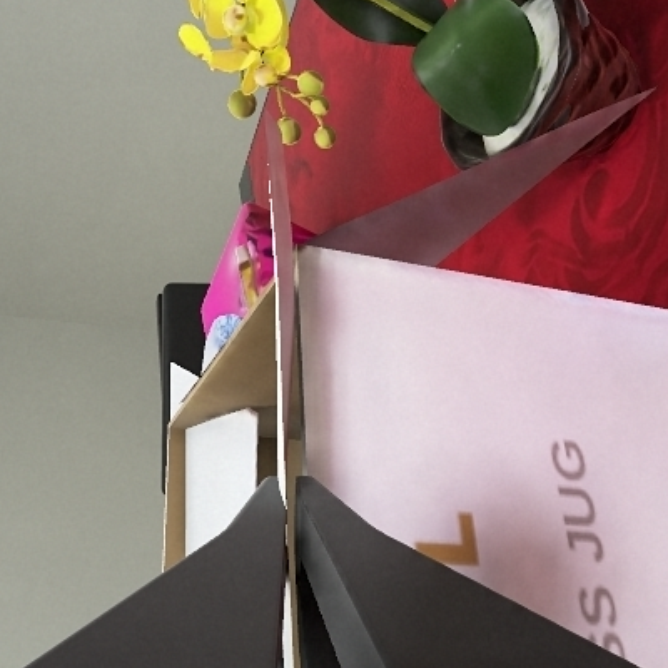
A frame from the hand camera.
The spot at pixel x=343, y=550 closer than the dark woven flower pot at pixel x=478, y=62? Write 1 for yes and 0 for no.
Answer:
1
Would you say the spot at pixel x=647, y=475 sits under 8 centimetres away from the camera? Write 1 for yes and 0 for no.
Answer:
0
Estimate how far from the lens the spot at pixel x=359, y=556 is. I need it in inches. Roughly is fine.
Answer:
about 3 inches
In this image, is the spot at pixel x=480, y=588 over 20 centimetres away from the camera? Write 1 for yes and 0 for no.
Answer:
0
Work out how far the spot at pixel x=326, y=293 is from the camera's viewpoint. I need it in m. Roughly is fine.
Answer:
about 0.17 metres
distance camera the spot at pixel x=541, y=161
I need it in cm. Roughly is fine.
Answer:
about 27 centimetres
